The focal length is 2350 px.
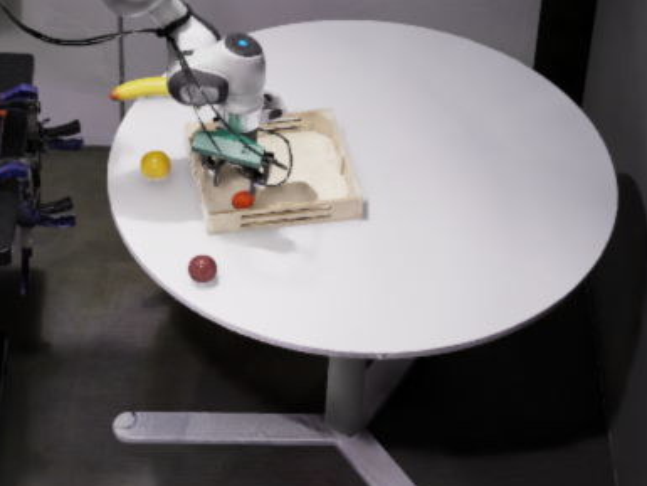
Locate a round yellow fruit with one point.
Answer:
(158, 160)

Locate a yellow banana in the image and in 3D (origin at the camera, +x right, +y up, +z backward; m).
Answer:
(150, 89), at (-0.350, 0.309, -4.756)

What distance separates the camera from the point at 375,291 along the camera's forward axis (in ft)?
14.36

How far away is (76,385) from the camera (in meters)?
5.20

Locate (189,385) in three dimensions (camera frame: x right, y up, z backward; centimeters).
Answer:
(-29.8, -31.7, -521.5)

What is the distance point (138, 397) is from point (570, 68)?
1348 mm

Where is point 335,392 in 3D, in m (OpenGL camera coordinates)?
(0.025, -0.318, -5.000)

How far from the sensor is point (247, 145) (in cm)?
418.3

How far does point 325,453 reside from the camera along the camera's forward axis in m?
5.09

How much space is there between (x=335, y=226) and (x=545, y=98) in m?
0.60

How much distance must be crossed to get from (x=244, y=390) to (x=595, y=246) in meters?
1.05

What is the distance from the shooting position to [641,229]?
4.83 metres

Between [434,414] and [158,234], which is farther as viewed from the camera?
[434,414]

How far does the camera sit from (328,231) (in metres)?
4.50

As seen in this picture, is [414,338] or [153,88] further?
[153,88]

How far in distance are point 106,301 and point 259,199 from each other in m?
0.95

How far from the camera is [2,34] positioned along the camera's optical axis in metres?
5.55

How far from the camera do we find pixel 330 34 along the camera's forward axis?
4961mm

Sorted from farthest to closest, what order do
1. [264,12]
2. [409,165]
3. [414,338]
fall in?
[264,12] → [409,165] → [414,338]
